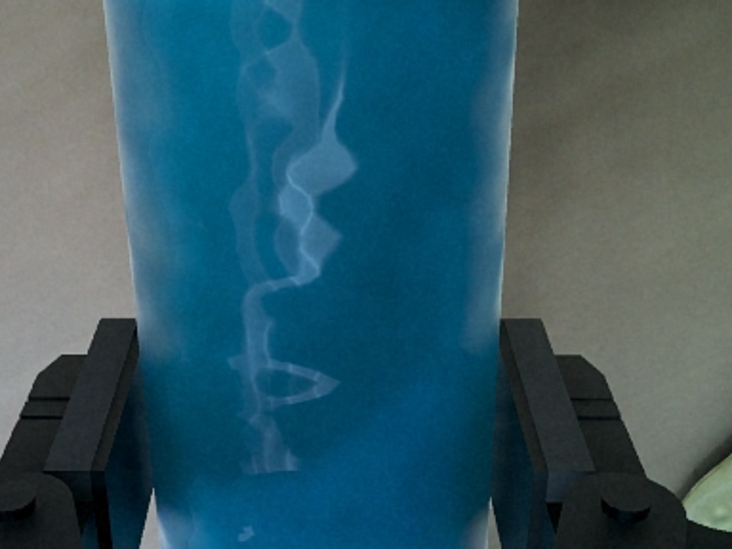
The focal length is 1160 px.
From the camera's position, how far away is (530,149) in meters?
0.221

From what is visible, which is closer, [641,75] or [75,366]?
[75,366]

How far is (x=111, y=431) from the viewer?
12.8 cm

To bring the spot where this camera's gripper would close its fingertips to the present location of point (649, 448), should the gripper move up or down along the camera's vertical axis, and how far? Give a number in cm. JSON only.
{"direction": "down", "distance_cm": 2.2}

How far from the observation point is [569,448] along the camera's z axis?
127 millimetres

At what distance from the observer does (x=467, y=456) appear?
0.456ft

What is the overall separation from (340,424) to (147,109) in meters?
0.039

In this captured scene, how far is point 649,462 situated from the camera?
0.836ft

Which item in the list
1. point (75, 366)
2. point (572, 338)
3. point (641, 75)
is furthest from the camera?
point (572, 338)

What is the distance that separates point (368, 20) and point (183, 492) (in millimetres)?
63

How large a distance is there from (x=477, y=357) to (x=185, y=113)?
0.045m

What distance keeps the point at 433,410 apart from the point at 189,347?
28 mm

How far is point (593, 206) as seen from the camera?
22.7cm

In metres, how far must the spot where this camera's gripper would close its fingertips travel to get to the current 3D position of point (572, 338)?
0.097

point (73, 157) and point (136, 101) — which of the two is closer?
point (136, 101)

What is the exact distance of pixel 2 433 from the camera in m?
0.246

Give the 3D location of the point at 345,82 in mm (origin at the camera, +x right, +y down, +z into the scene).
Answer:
(-2, -18, 109)

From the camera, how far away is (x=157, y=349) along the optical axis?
13.2 centimetres

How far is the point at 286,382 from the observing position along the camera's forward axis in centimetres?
12.4

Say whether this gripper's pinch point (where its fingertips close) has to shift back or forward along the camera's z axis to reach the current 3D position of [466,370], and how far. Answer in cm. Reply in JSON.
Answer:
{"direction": "back", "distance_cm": 2.4}

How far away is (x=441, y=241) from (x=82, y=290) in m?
0.128

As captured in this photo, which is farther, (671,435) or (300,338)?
(671,435)

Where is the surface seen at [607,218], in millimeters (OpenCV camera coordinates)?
(47, -11, 228)

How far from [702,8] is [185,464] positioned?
5.16 inches

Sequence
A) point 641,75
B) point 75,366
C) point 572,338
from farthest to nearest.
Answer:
point 572,338
point 641,75
point 75,366

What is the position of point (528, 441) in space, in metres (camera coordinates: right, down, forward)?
(0.018, 0.018, 0.128)

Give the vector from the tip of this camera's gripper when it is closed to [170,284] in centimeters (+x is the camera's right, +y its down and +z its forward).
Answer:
(-1.5, -1.5, -3.1)
